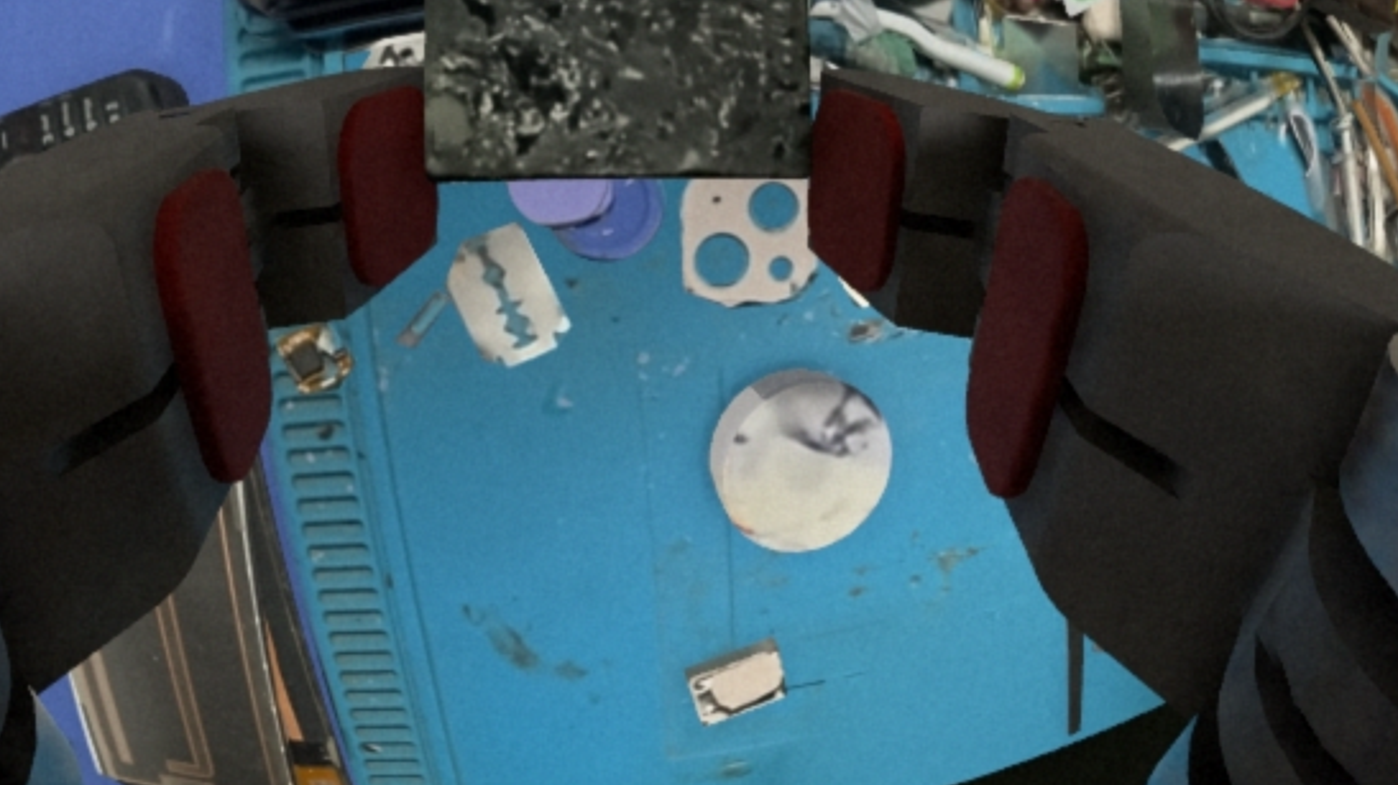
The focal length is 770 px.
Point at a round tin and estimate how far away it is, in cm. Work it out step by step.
Pixel: (831, 443)
Endpoints: (735, 523), (864, 394)
Size in pixels = sqrt((864 - 735)^2 + (523 - 394)^2) = 182 px
Real size: about 4.6 cm
Depth = focal length * real size / size in pixels = 770 * 4.6 / 182 = 19.5 cm
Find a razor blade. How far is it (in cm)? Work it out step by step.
Pixel: (535, 326)
Endpoints: (473, 238), (533, 357)
Size in pixels = sqrt((533 - 473)^2 + (357 - 238)^2) = 133 px
Real size: about 3.3 cm
Depth = focal length * real size / size in pixels = 770 * 3.3 / 133 = 19.1 cm
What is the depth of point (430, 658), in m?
0.200
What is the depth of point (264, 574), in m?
0.191
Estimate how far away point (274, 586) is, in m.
0.192
